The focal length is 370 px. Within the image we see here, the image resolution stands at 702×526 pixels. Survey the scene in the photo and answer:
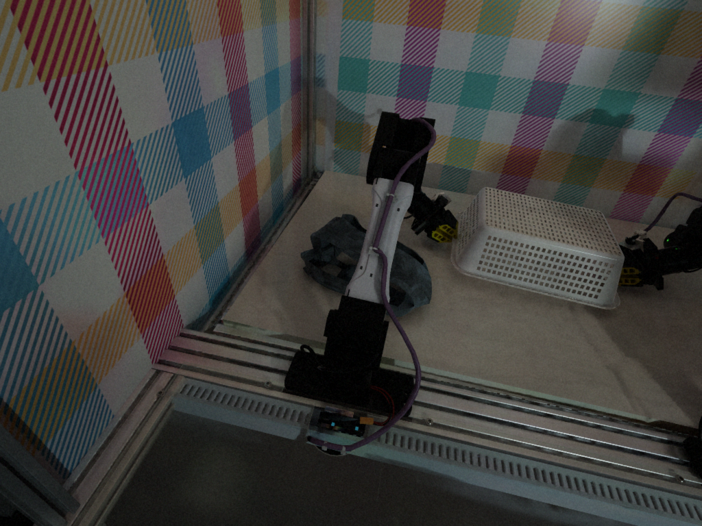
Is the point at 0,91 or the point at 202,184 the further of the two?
the point at 202,184

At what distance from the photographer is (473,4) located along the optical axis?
0.905m

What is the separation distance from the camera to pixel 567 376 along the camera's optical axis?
0.650m

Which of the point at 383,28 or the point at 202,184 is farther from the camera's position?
the point at 383,28

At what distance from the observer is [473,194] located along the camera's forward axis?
3.899ft

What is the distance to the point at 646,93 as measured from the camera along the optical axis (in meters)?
0.942

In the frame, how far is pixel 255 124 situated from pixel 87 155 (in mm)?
445

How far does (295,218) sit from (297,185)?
0.849ft

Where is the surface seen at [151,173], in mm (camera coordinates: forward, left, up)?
(511, 274, 123)

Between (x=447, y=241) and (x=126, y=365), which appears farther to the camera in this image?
(x=447, y=241)

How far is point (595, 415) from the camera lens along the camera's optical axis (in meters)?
0.618

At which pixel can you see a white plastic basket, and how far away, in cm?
[470,256], 78.8 cm

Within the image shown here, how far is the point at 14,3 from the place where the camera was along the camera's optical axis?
310mm

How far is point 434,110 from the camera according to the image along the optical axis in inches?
41.93

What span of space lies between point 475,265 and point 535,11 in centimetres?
64.2

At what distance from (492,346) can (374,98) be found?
76.8 cm

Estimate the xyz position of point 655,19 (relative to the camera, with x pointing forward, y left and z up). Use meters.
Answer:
(0.855, -0.702, 0.561)

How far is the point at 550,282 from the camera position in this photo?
76.7cm
